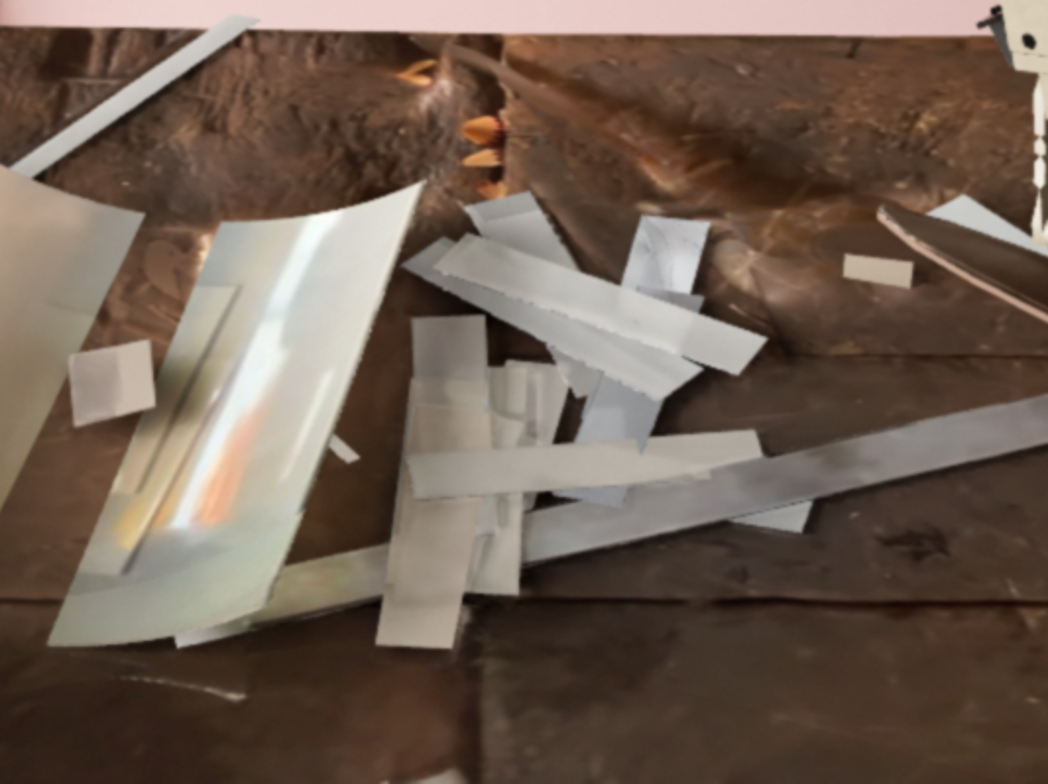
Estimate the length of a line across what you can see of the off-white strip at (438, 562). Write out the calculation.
Physical span: about 2.5 cm
Endpoints: (391, 554), (467, 567)
Apparent span = sqrt((467 - 391)^2 + (567 - 554)^2) = 77 px
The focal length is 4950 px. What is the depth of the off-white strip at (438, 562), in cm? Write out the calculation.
Depth = focal length * physical span / apparent span = 4950 * 2.5 / 77 = 160.7 cm
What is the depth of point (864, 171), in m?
1.74
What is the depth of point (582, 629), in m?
1.55
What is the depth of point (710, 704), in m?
1.52
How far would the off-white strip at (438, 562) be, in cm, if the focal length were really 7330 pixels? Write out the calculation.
Depth = focal length * physical span / apparent span = 7330 * 2.5 / 77 = 238.0 cm
